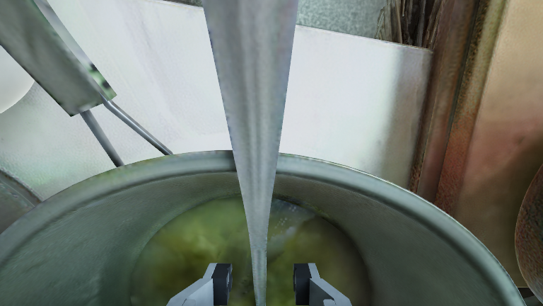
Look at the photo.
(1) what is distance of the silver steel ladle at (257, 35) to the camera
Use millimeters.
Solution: 55 mm
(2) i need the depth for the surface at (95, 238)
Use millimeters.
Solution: 143 mm
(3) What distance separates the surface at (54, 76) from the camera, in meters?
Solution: 0.072 m
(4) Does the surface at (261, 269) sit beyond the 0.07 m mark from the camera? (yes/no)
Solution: yes
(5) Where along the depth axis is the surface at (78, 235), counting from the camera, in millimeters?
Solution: 130 mm
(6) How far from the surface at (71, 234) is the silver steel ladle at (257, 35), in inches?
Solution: 6.1 in
